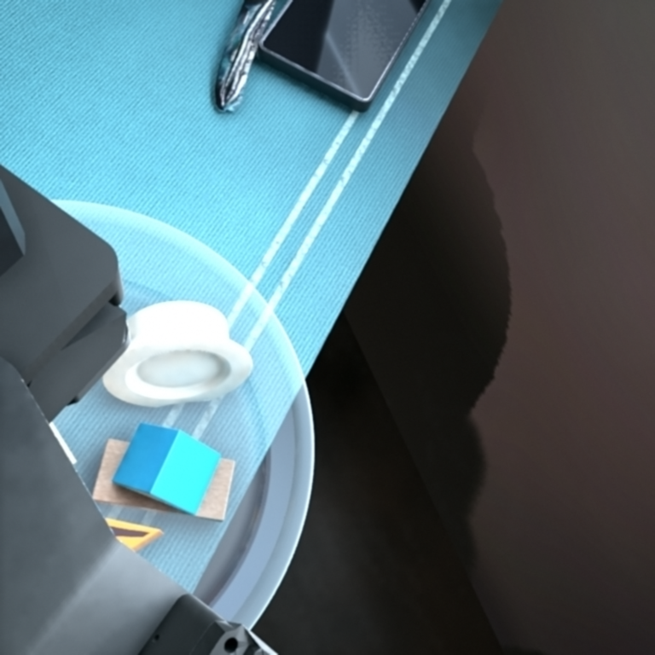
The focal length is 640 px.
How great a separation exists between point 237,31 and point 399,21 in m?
0.108

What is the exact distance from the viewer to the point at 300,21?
40.6 centimetres

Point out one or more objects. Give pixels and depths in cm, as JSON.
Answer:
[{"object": "white dish", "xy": [188, 356], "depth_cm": 28.5}, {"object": "blue block", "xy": [165, 477], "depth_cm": 27.1}, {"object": "brown wooden block", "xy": [117, 450], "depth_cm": 28.8}]

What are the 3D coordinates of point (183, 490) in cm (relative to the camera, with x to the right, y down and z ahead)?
(-6.3, 7.1, 27.9)

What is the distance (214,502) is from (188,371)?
0.061 meters

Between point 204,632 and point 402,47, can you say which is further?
point 402,47

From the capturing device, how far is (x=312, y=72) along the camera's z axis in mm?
393

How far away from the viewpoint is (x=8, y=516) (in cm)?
9.5

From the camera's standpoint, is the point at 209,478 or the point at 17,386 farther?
the point at 209,478

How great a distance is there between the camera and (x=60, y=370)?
126mm

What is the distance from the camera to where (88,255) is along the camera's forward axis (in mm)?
116

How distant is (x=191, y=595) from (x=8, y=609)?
26mm

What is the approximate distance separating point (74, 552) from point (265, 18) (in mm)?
383

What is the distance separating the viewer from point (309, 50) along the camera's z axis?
0.399 metres

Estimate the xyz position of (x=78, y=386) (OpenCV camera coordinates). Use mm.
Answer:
(-52, 12, 133)

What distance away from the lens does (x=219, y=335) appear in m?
0.279

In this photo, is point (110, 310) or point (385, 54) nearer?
point (110, 310)

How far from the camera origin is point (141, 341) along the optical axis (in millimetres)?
265
